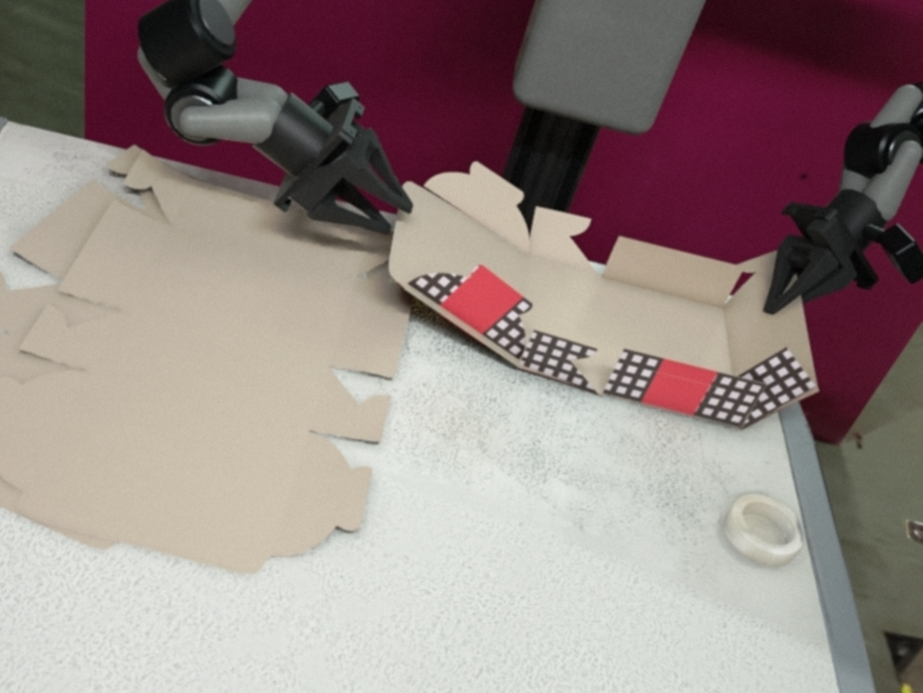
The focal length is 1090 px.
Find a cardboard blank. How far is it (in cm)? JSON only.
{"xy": [139, 434], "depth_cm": 82.3}
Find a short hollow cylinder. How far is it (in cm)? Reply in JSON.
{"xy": [745, 526], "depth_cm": 87.4}
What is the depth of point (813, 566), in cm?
88.5
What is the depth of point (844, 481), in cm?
229.1
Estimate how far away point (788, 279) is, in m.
1.090
